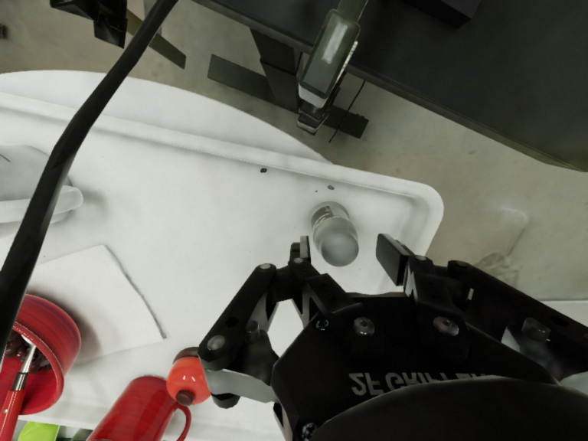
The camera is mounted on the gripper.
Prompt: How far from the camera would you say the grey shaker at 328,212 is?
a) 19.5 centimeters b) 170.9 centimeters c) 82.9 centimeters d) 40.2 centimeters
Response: a)

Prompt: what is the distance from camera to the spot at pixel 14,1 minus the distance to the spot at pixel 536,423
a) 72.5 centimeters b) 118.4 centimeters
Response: a)

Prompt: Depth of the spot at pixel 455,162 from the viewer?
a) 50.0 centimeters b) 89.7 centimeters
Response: b)

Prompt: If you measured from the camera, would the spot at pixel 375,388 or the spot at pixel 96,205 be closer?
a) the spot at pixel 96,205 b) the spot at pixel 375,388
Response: b)

